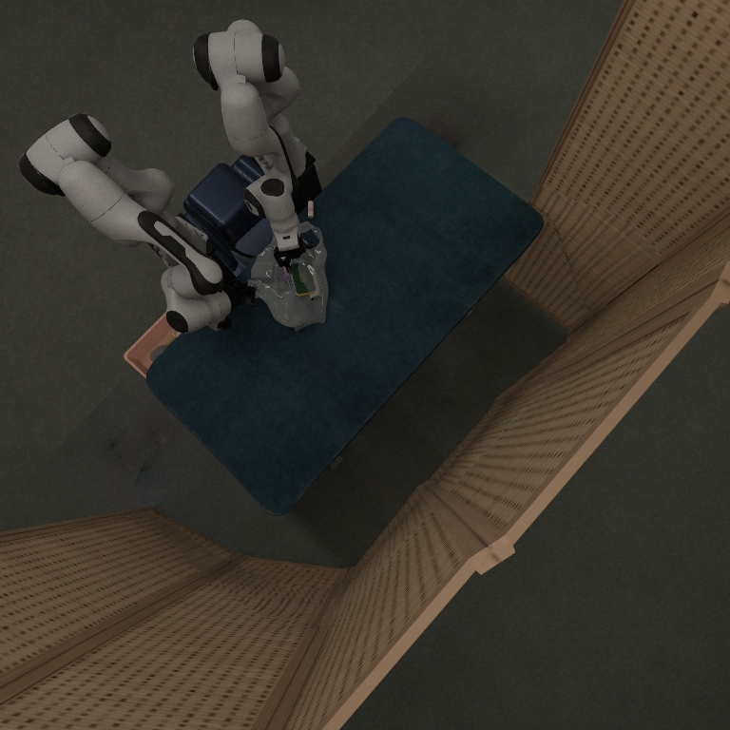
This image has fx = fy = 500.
If you stretched a string from the spot at (657, 105) straight to the clear plastic bag at (273, 280), how long would it be? approx. 1.22 meters
How much is the distance from the spot at (47, 549) to the spot at (250, 200)? approx. 1.25 meters
Seen from the camera, which is farther off, the clear plastic bag at (273, 280) or the spot at (9, 573)? the clear plastic bag at (273, 280)
what is distance of the spot at (47, 549) to the camera approx. 1.55 meters
Could you estimate how far the spot at (657, 105) is from the camera? approx. 1.15 meters
Please tell me the depth of the spot at (237, 217) as seen from the camera. approx. 1.85 meters
How far from the camera would you say the spot at (379, 615) is? approx. 0.91 meters
